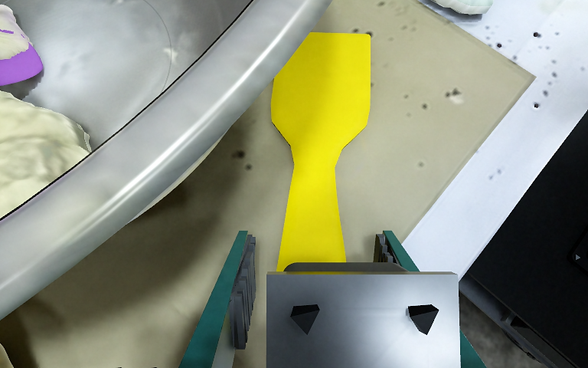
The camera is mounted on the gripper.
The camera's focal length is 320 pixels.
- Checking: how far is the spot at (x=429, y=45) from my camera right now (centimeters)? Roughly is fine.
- The camera is 21 cm from the spot at (x=429, y=45).
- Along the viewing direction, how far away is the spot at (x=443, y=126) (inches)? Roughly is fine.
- About 8 in.
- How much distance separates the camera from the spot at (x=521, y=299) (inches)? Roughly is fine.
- Looks like 23 in.
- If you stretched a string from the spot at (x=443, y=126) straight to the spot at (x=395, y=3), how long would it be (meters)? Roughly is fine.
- Just about 0.10 m.
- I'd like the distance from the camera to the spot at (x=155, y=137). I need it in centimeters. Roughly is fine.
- 5 cm.
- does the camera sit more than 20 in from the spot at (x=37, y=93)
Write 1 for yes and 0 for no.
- 0
